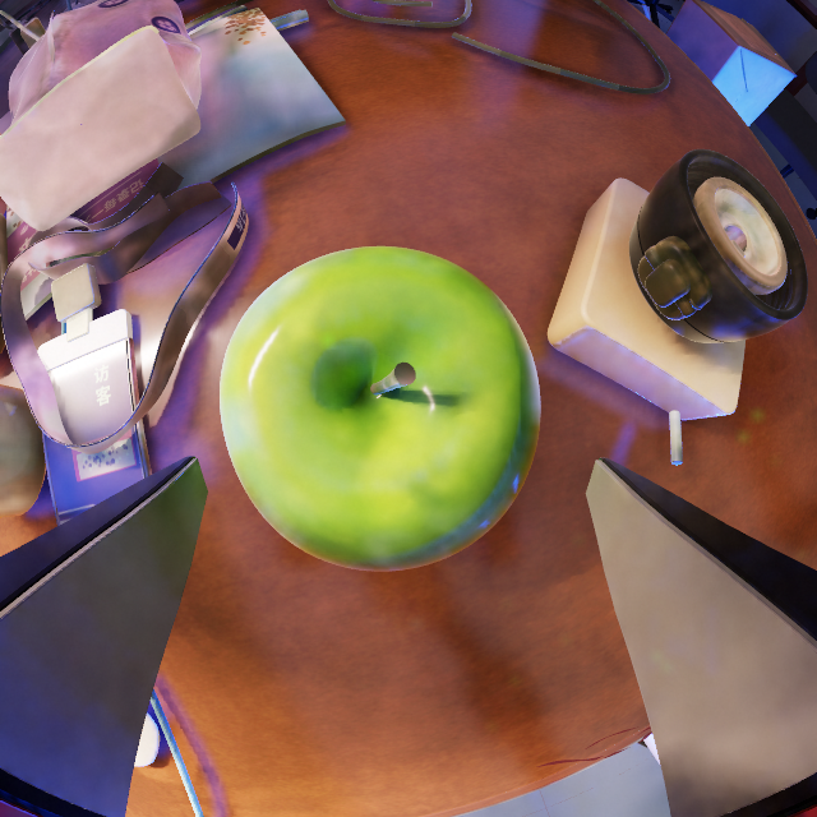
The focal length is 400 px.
distance from fingertips to the pink tissue pack seen at (124, 61)? In centimeters, please. Answer in JSON. Answer: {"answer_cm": 17.9}
In the end effector's frame, what is the left/right and up/down move toward the lanyard seen at (149, 217)? In centimeters, please. Answer in JSON. Use signs: + is right and up. Answer: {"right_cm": -11.4, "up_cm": 6.2}
How far do I shift left or right to line up with the black bottle cap seen at (707, 286)? In centimeters, please. Answer in JSON. Use signs: + is right. Answer: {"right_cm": 8.3}
